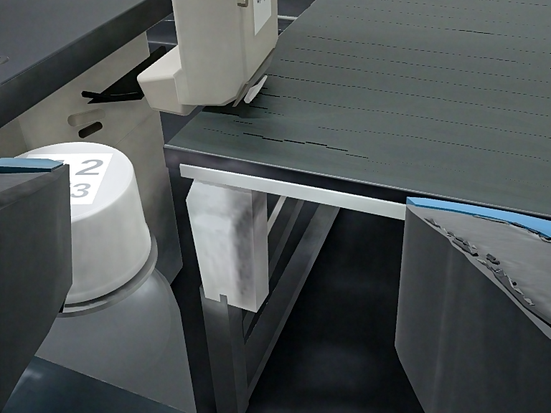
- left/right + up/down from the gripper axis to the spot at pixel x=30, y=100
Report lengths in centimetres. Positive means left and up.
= [6.4, 2.1]
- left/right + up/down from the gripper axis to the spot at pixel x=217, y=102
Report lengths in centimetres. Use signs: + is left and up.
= [1.4, 1.7]
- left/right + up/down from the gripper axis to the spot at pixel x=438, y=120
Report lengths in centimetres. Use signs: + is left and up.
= [-6.2, 1.1]
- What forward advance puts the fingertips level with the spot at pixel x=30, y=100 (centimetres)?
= 6.1
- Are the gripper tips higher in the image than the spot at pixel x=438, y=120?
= no
